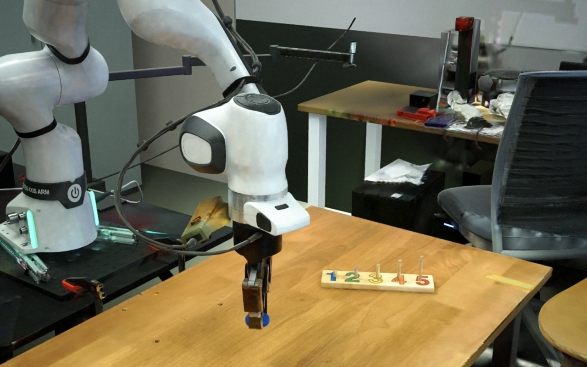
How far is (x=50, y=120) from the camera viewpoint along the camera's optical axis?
4.624ft

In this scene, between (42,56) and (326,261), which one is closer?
(42,56)

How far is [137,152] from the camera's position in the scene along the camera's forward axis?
3.695 ft

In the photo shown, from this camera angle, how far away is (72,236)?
4.904 ft

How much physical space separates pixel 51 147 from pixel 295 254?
0.538 meters

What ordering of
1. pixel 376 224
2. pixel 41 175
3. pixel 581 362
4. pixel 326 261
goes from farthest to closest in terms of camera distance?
pixel 376 224, pixel 326 261, pixel 41 175, pixel 581 362

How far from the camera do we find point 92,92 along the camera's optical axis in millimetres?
1472

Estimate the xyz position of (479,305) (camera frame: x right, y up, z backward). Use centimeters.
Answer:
(34.2, -22.4, -137.8)

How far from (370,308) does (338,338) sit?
4.89 inches

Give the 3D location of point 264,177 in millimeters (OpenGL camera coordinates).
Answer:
(-41, 9, -1056)

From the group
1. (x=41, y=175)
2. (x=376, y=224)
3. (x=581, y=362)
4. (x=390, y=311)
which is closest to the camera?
(x=581, y=362)

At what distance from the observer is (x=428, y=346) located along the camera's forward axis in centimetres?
124.4

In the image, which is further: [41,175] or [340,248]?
[340,248]

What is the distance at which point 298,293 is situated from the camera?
1420 millimetres

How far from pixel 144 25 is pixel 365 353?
625mm

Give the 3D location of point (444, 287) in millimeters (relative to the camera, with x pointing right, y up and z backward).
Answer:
(292, -201, -1444)

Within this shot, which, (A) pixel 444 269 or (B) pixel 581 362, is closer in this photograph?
(B) pixel 581 362

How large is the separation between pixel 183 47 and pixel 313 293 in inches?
20.89

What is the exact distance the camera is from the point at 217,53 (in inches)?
46.55

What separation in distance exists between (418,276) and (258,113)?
1.881ft

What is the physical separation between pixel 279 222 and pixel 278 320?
0.345 m

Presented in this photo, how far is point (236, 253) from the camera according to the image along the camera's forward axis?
159.0 centimetres

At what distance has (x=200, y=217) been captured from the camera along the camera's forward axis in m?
1.094
